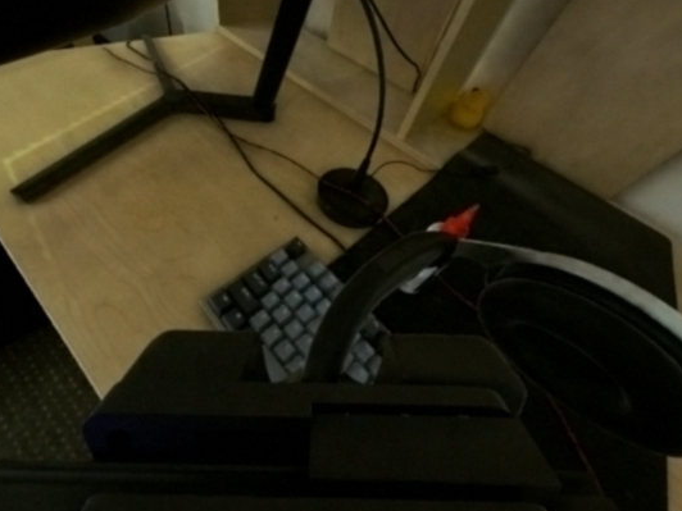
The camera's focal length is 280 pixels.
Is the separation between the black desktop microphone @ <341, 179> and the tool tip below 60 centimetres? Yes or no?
Yes

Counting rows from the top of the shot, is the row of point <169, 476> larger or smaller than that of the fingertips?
Larger

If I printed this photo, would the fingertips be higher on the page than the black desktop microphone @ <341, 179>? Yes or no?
No

